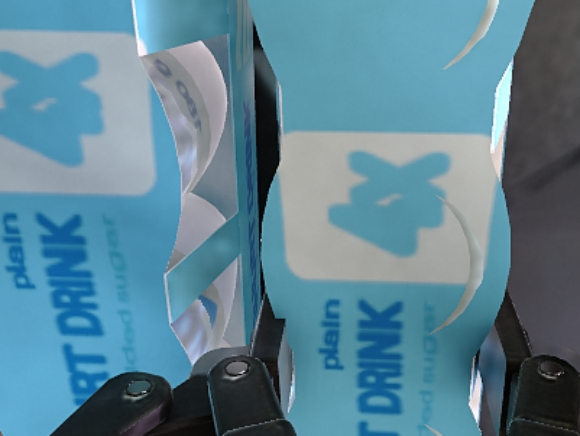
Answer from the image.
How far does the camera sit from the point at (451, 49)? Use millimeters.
~120 mm.
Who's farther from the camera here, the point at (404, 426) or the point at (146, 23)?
The point at (404, 426).
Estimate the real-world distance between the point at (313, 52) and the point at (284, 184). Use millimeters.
~28 mm.
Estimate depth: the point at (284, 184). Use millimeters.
~136 mm.
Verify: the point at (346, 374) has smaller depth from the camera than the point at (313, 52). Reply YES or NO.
NO.
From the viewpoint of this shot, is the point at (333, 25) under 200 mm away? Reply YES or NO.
YES.
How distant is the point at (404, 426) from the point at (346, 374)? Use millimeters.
~21 mm.
